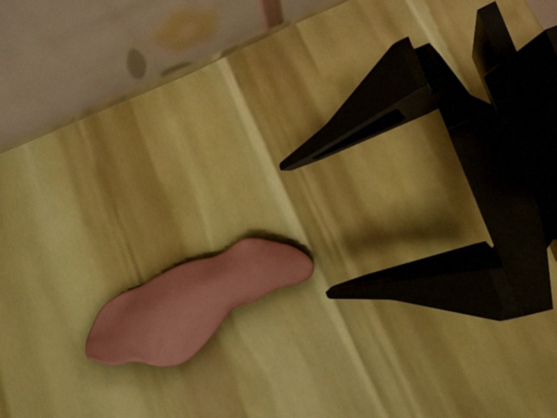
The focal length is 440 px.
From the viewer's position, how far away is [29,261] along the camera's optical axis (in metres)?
0.300

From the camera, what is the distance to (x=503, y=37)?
15.3cm

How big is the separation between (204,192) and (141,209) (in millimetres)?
46

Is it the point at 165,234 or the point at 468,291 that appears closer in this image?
the point at 468,291

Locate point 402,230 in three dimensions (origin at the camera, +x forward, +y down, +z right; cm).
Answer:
(29.1, 1.4, 8.0)

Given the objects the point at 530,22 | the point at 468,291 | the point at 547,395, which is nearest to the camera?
the point at 468,291

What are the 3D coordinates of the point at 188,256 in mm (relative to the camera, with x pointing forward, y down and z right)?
(295, 32, -62)

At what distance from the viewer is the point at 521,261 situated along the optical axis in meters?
0.157

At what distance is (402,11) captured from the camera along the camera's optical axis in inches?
12.70

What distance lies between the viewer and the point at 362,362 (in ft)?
0.906

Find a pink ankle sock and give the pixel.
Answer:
[138, 324]

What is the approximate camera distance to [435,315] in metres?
0.280

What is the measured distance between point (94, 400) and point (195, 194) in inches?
5.97

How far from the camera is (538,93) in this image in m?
0.095

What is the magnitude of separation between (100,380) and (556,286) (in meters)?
0.294

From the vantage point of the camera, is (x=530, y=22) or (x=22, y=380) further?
(x=530, y=22)

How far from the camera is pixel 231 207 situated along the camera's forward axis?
0.300 m

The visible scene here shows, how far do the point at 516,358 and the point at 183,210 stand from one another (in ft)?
0.747
